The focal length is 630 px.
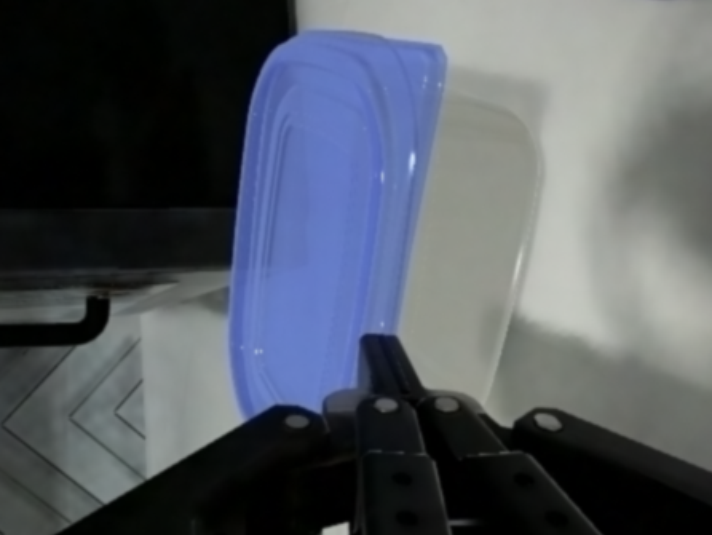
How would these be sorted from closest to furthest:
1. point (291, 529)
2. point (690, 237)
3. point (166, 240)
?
point (291, 529)
point (690, 237)
point (166, 240)

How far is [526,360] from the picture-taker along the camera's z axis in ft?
0.739

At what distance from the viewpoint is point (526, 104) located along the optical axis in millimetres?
224

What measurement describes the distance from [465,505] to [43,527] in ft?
2.982

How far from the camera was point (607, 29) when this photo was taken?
0.195m

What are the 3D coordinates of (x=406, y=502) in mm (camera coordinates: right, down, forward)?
(7, 34, 90)

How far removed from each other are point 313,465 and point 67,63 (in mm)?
282

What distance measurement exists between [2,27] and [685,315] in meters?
0.318

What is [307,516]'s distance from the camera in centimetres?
11.7

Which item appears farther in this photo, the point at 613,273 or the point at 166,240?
the point at 166,240

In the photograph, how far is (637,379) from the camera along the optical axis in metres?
0.187

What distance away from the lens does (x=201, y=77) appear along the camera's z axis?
0.350 m

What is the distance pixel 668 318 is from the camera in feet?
0.587

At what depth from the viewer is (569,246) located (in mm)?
208

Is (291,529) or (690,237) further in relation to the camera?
(690,237)

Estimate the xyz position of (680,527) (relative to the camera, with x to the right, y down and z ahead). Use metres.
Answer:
(0.053, 0.043, 0.107)

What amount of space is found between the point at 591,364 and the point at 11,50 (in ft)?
0.973
